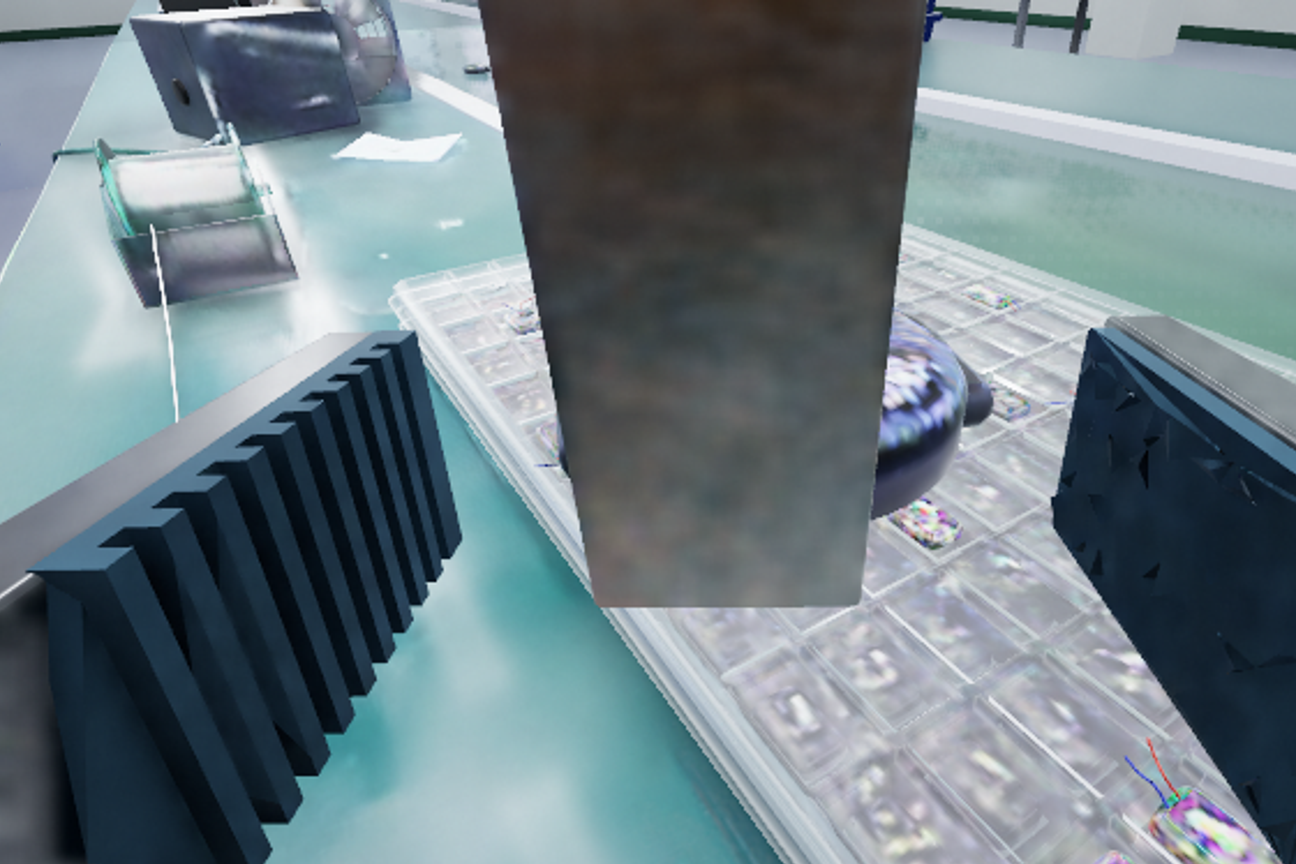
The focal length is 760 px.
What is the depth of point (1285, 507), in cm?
4.5
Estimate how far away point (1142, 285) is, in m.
0.486
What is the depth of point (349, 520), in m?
0.061
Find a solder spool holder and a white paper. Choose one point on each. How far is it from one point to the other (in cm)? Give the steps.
Solder spool holder: pixel (227, 232), depth: about 44.4 cm
White paper: pixel (426, 153), depth: about 73.4 cm
Offset in the image plane: about 16.4 cm
Depth offset = 73.4 - 44.4 = 29.0 cm
Distance = sqrt(offset in the image plane^2 + depth offset^2) = sqrt(16.4^2 + 29.0^2) = 33.3 cm
